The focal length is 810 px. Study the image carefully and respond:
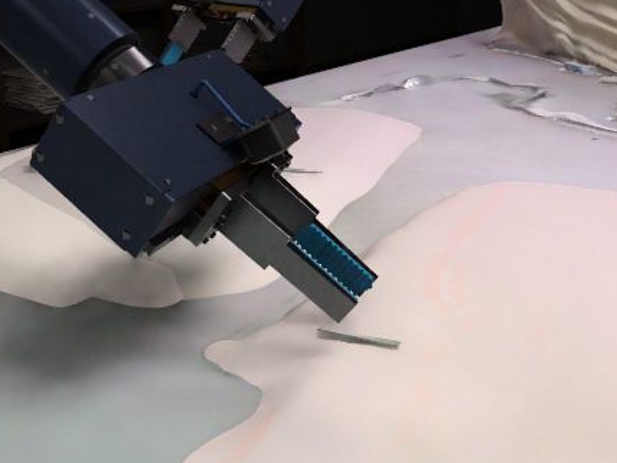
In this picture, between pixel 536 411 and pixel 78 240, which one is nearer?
pixel 536 411

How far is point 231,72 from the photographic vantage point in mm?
507

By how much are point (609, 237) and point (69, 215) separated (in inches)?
16.89

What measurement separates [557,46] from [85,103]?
1075 millimetres

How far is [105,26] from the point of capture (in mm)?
445

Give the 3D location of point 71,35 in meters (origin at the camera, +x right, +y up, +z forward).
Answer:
(-0.129, 0.106, 0.438)

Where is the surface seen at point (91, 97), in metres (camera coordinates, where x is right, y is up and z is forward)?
(-0.108, 0.067, 0.401)

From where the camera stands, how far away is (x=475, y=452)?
1.206 ft

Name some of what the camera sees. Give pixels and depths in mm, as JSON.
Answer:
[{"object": "flat white cloth", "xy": [42, 238], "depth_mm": 638}]

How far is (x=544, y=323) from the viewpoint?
0.468 metres

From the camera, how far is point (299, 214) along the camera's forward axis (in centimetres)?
46.7

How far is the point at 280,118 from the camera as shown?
432mm

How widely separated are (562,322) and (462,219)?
16.4 centimetres

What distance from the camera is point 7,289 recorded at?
1.873 feet

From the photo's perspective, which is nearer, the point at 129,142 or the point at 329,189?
the point at 129,142

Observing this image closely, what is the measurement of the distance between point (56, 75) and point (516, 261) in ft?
1.030

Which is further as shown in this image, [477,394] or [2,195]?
[2,195]

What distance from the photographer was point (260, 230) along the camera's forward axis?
0.436 meters
